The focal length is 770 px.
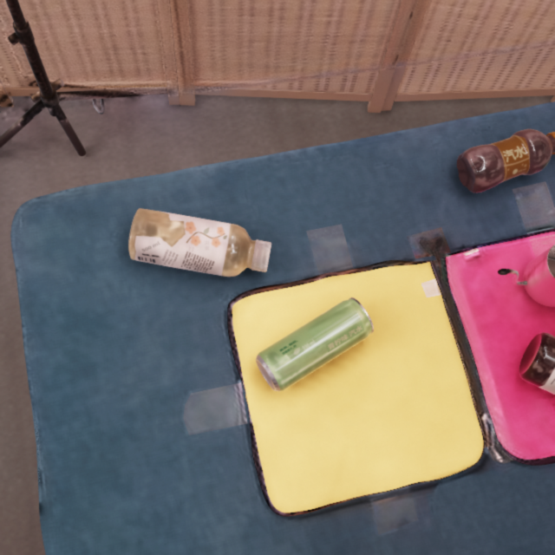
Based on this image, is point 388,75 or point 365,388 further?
point 388,75

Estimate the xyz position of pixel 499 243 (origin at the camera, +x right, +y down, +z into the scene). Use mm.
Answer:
(310, -48, 1077)

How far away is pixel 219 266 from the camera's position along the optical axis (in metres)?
0.989

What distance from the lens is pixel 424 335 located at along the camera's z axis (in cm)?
102.7

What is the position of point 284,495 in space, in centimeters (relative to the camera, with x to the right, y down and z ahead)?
(0.9, 26.8, 95.0)

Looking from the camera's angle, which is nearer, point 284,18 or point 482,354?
point 482,354

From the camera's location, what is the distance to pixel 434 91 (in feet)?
6.261

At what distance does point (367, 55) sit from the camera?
1.746 meters

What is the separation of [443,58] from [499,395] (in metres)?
1.011

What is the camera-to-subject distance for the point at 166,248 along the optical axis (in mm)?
980

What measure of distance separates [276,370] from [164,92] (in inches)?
44.64

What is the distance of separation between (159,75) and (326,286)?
0.986 m

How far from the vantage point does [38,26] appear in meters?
1.620

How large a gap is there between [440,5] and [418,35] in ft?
0.329

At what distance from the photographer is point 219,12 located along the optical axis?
1606 millimetres

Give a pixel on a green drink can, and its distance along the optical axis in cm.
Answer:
[323, 346], 95.7 cm

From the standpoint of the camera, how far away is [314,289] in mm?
1037

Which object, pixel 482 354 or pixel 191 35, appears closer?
pixel 482 354

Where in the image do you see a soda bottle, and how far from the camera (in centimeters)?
(480, 159), 104.9 centimeters

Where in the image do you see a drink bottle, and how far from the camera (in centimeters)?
[233,244], 98.3 centimeters
